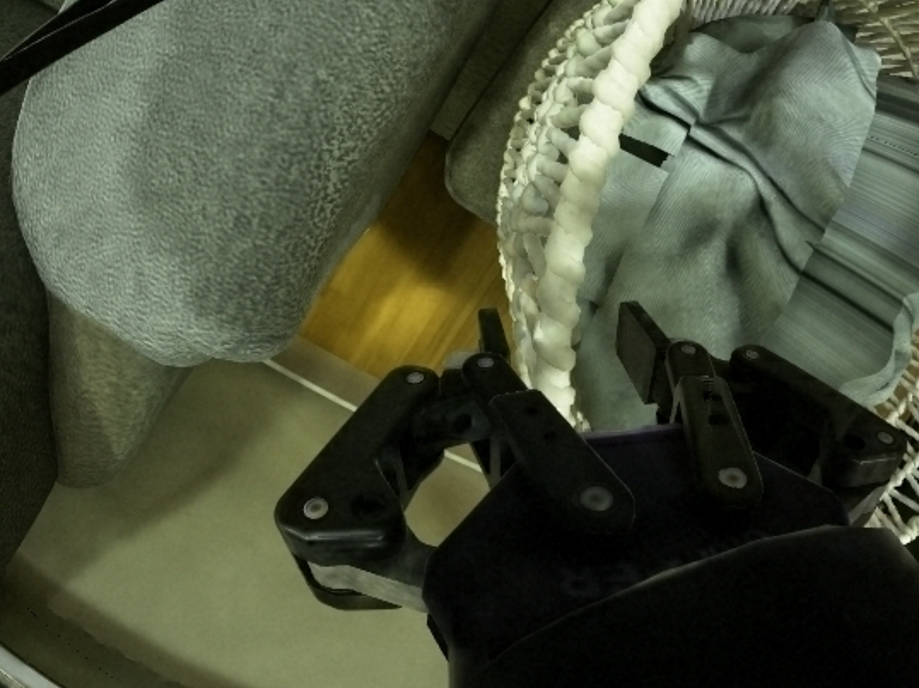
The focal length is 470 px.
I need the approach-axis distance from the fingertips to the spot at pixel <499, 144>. The spot at pixel <499, 144> is 31.8 centimetres ahead.
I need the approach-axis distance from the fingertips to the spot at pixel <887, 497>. The spot at pixel <887, 497> is 4.5 centimetres ahead.
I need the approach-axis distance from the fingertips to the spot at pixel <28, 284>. The spot at pixel <28, 284> is 5.0 centimetres ahead.
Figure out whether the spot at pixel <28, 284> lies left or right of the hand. Easy: left.
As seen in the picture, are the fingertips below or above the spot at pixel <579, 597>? The fingertips appear above the spot at pixel <579, 597> in the picture.
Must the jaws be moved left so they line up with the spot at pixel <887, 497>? No
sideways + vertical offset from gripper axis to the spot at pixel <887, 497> It's 37.4 centimetres to the right and 21.8 centimetres down in the gripper's frame.
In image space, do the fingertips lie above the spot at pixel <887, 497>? Yes.
